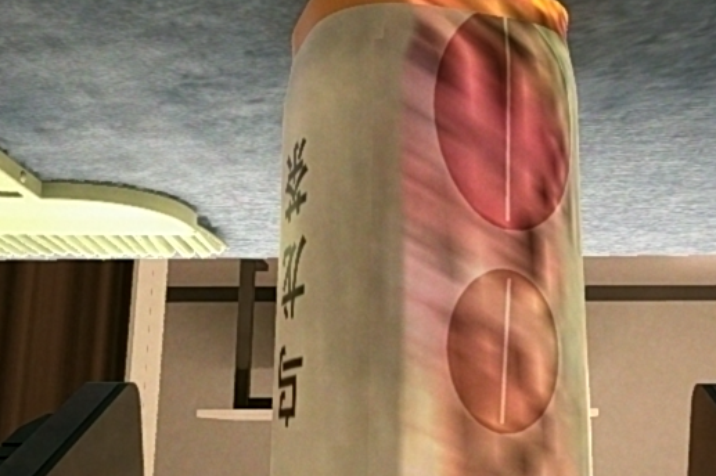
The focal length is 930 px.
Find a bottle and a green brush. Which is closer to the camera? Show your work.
Bottle: pixel (410, 170), depth ≈ 18.5 cm
Green brush: pixel (122, 222), depth ≈ 40.2 cm
Comparison: 18.5 < 40.2
Answer: bottle
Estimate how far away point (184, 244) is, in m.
0.45
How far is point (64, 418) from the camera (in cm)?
12.6
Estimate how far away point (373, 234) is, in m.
0.18
